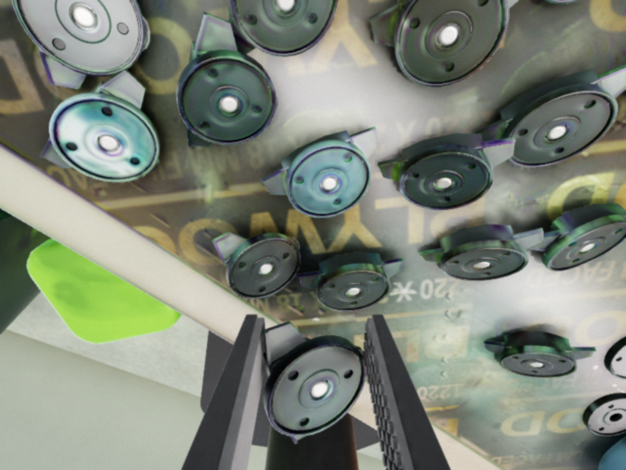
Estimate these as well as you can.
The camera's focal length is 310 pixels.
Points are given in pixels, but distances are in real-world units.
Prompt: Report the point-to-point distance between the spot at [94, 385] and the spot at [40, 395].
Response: 24.8 cm

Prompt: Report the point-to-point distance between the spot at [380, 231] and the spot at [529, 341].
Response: 13.0 cm

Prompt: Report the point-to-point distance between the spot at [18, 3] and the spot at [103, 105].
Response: 4.1 cm

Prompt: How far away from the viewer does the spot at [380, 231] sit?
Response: 18.5 cm

